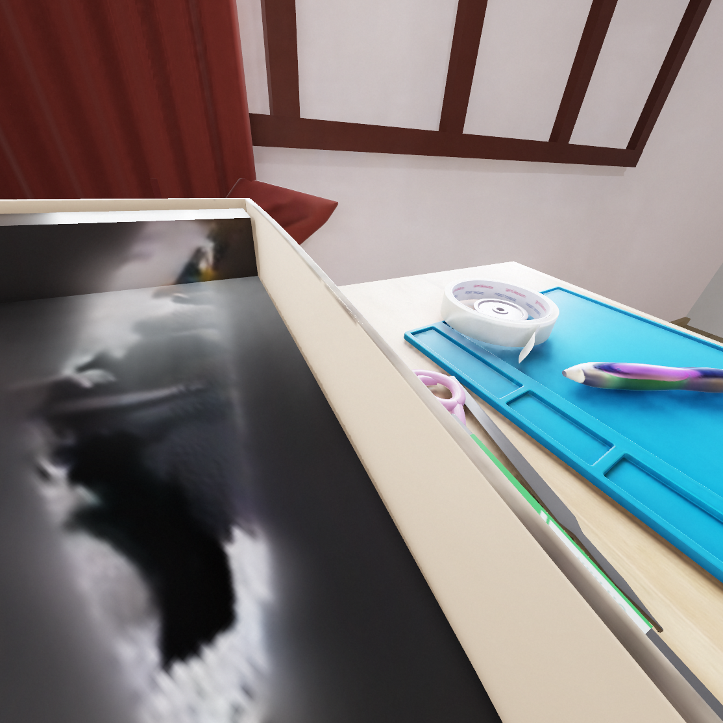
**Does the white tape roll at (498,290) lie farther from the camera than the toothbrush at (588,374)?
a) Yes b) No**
a)

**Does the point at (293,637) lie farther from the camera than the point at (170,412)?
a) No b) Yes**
a)

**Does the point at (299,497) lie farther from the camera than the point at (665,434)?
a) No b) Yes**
a)

